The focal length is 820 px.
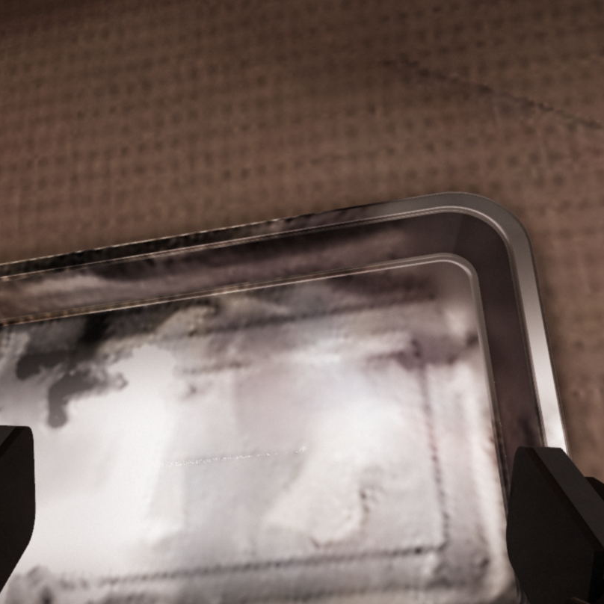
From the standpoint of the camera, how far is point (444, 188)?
0.336 m

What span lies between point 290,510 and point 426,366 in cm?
7.4

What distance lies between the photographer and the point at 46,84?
394mm

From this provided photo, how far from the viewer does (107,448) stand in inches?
12.75

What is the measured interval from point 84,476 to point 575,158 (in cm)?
23.3

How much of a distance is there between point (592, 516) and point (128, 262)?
0.245 metres

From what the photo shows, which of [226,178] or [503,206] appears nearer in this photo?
[503,206]

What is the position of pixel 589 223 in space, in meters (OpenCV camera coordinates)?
(0.111, -0.030, 0.320)

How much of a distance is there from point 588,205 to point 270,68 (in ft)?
0.500

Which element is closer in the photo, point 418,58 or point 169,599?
point 169,599

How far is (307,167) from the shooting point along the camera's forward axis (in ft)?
1.153

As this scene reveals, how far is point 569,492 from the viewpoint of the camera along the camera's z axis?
0.411 feet

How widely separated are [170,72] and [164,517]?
20.4 cm

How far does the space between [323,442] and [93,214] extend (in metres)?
0.147

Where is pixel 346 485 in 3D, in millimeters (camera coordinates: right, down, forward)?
(16, 67, 302)

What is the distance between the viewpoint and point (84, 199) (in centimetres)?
36.7

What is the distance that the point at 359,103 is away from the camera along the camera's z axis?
35.7 centimetres

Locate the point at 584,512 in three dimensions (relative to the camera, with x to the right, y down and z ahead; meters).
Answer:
(0.041, 0.030, 0.119)

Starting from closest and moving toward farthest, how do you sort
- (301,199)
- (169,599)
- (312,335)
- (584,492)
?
(584,492) → (169,599) → (312,335) → (301,199)

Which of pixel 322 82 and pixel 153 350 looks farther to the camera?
pixel 322 82

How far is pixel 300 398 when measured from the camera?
0.316 meters

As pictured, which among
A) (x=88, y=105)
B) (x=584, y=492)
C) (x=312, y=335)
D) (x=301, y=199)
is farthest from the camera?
(x=88, y=105)

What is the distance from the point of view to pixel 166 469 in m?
0.316
